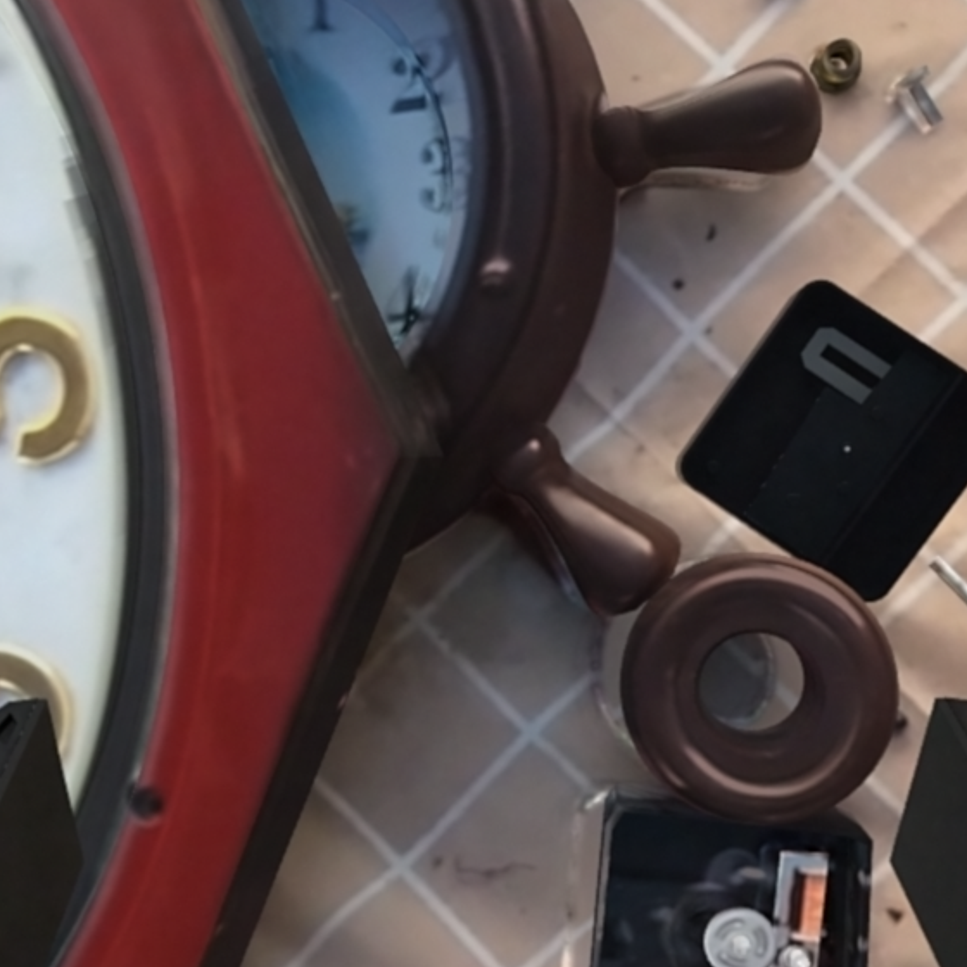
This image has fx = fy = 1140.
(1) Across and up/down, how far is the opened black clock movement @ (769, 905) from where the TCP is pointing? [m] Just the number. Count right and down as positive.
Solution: (+0.073, +0.122)
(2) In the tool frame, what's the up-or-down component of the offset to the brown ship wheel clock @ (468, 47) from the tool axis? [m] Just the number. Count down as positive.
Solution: -0.059
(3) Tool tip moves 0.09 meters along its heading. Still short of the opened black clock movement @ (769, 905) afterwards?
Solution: No
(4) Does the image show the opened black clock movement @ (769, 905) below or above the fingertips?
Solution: Below
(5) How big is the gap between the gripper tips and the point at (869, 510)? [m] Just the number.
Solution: 0.151
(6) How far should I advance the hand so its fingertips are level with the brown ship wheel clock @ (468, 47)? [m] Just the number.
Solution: 0.145
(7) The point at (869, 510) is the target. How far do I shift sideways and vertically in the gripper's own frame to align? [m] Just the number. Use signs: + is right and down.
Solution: (+0.097, +0.040)
